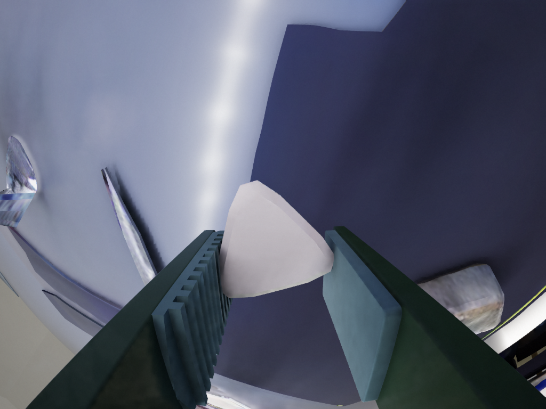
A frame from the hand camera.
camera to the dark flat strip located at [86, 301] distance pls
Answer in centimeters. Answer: 39.3 centimeters.
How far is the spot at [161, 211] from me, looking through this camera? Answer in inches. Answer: 7.8 inches.
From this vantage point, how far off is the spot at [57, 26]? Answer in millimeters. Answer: 119 millimeters.
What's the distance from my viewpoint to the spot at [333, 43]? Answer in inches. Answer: 4.1 inches.
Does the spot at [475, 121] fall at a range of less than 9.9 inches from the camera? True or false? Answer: True.
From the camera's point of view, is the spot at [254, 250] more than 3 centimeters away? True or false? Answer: True.
